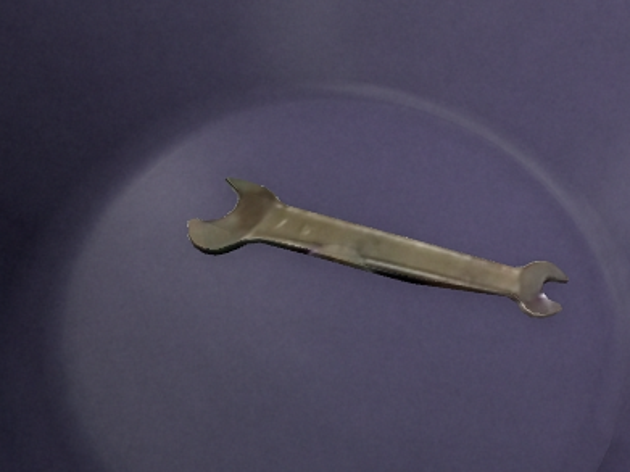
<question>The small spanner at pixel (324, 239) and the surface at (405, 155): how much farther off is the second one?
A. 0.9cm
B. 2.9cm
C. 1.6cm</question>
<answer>B</answer>
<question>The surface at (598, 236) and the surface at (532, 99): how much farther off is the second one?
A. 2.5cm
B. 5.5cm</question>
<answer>A</answer>
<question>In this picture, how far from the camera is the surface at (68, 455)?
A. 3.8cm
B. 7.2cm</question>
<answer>B</answer>
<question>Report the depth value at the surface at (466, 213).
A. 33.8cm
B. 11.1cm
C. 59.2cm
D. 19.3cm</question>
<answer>B</answer>
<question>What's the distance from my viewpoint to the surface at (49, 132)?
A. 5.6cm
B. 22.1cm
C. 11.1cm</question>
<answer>C</answer>
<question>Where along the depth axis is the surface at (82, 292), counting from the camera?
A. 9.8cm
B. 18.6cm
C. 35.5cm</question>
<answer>A</answer>
